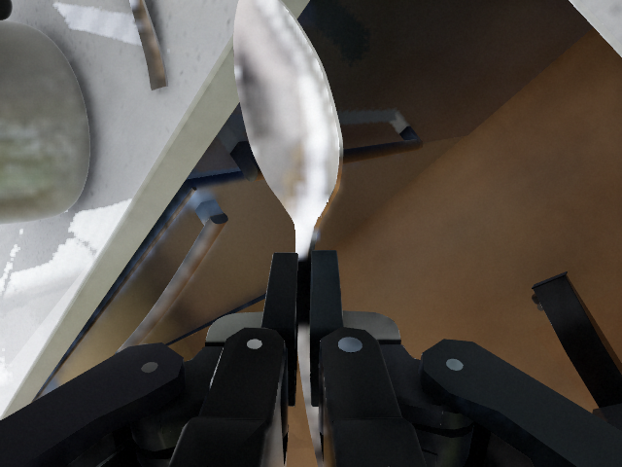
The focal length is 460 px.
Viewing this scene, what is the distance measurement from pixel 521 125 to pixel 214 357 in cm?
106.5

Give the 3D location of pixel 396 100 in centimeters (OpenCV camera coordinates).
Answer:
(9.5, -14.9, 52.1)

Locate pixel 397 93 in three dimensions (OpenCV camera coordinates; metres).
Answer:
(0.093, -0.151, 0.504)

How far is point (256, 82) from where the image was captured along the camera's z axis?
0.125 metres

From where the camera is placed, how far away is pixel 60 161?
0.334 meters

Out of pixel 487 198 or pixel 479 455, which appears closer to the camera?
pixel 479 455

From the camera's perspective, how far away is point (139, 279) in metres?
0.504

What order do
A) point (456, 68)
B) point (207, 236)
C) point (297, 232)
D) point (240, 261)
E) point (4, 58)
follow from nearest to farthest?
point (297, 232) < point (4, 58) < point (207, 236) < point (456, 68) < point (240, 261)

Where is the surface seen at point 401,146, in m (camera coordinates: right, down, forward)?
(0.114, -0.109, 0.584)

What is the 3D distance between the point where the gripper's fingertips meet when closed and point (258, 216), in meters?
0.440

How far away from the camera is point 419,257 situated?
4.010ft

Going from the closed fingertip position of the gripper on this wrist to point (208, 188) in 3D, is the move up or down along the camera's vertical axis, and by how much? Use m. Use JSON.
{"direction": "up", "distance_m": 0.053}

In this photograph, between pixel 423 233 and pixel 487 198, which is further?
pixel 423 233

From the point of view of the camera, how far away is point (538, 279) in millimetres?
1056

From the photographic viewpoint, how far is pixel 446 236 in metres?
1.165

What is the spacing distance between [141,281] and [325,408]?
47.7cm

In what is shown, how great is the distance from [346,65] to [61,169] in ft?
0.764

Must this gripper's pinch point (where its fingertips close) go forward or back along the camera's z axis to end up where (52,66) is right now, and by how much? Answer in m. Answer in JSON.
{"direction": "forward", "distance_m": 0.194}

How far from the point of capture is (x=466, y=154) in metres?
1.091

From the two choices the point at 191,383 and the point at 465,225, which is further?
the point at 465,225

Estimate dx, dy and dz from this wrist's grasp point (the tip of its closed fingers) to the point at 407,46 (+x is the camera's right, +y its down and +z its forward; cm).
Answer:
(8.8, -18.2, 28.5)

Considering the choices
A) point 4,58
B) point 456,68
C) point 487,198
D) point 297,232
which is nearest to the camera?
point 297,232

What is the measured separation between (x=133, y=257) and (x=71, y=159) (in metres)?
0.144

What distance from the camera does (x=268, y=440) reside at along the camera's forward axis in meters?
0.067

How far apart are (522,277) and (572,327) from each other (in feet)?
0.623

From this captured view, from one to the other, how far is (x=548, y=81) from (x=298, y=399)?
1.228 m

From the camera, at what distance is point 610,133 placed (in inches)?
36.08
